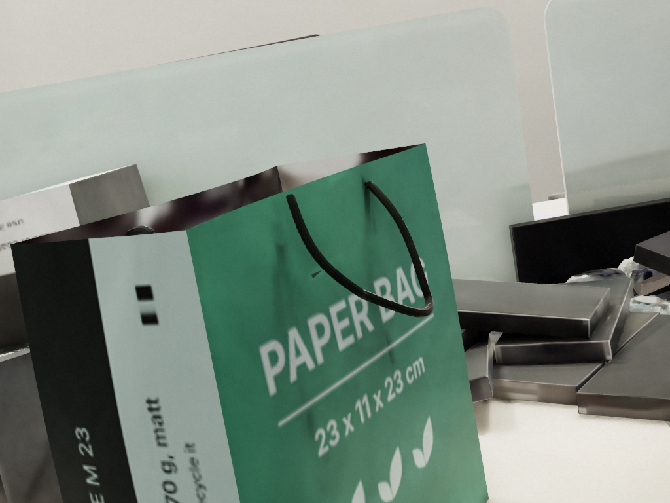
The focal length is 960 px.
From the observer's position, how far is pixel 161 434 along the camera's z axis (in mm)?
413

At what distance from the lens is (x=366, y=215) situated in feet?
1.670

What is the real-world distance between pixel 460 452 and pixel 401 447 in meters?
0.079

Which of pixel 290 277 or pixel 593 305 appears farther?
pixel 593 305

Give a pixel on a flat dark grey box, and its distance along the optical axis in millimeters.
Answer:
(553, 310), 799 millimeters

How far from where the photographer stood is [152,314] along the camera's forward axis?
40.0 cm

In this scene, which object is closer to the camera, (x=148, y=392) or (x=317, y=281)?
(x=148, y=392)

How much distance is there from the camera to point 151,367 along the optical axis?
40.7cm

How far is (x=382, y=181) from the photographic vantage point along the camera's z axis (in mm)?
526

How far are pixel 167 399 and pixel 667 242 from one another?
2.056ft

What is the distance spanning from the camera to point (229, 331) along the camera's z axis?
15.85 inches

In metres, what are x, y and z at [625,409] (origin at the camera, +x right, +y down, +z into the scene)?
(0.210, 0.114, 0.693)

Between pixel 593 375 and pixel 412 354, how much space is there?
0.275 metres

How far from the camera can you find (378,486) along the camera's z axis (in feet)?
1.614

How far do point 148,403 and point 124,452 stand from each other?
0.031 m

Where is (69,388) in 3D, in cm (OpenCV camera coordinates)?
(-12.2, 6.3, 44.2)

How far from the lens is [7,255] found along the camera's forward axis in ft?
2.375

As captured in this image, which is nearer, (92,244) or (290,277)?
(92,244)
